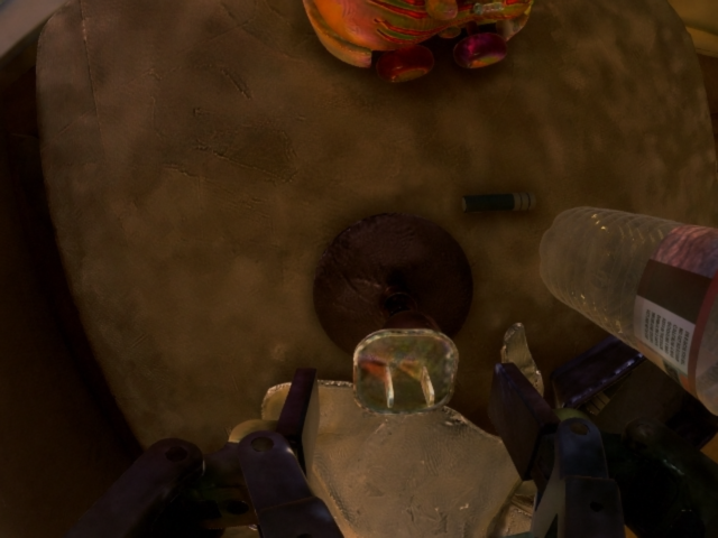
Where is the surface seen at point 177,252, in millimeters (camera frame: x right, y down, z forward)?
(-113, -10, 204)

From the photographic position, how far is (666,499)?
2.05 inches

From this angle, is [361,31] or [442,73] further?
[442,73]

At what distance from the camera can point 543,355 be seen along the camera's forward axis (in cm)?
22.0

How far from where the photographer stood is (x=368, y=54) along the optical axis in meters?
0.152

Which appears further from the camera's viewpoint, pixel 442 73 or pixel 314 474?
pixel 314 474

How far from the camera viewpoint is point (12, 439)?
134 mm

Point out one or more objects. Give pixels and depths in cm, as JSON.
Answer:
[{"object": "small translucent block", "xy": [402, 372], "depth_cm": 12.0}, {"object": "candle holder", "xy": [431, 286], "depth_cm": 19.3}]

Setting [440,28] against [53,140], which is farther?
[53,140]

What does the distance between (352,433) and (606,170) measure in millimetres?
236

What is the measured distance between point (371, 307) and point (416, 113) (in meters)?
0.111

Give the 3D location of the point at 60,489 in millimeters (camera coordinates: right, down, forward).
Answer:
(-209, 154, 153)

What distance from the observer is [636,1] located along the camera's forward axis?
158mm

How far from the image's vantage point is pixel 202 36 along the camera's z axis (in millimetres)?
172

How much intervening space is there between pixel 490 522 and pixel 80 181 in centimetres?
36.3

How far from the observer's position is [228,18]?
0.170m

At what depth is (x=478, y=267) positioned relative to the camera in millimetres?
206

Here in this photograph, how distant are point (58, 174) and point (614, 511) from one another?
0.321 meters
